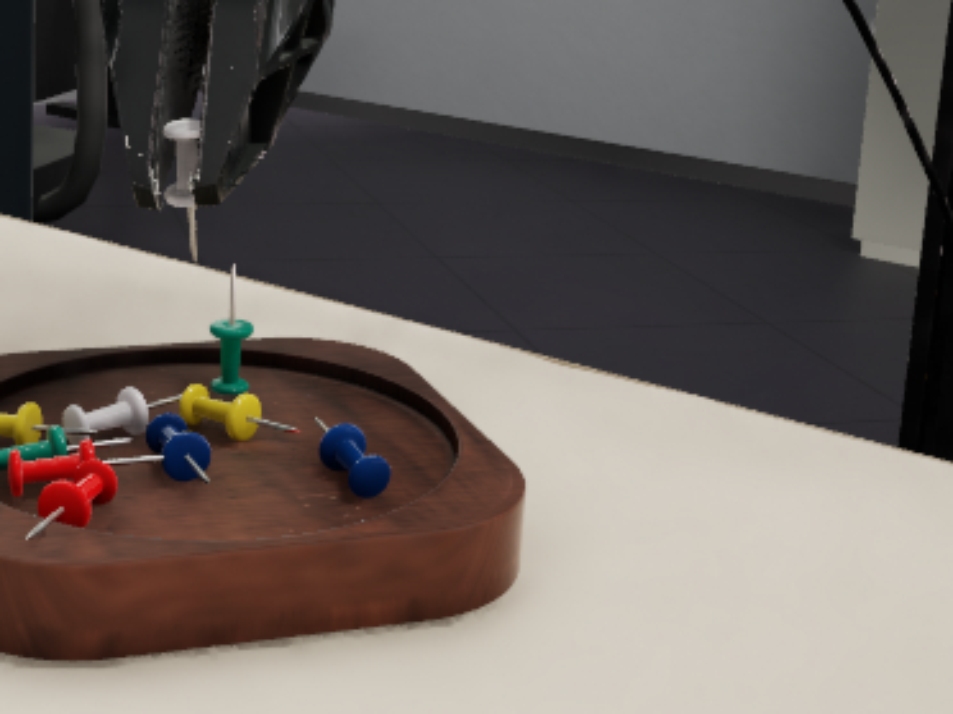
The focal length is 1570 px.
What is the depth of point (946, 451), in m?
1.151
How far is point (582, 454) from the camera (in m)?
0.292
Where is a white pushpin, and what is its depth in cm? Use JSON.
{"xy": [178, 190], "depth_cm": 24.5}
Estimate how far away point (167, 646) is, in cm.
21.3
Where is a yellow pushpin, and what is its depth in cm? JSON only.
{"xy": [26, 423], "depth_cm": 24.9}
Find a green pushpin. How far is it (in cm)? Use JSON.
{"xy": [226, 333], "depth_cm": 27.8}
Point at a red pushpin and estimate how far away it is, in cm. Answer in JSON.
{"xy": [29, 472], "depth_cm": 23.4}
